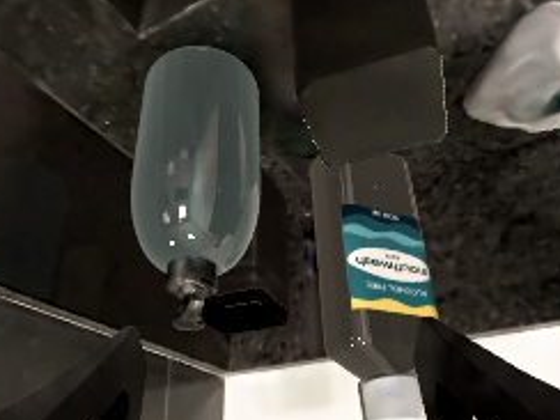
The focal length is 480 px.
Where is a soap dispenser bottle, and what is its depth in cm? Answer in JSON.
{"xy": [198, 109], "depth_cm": 27.3}
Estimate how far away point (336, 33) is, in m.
0.231
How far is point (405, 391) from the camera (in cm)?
30.6
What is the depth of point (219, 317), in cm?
41.7
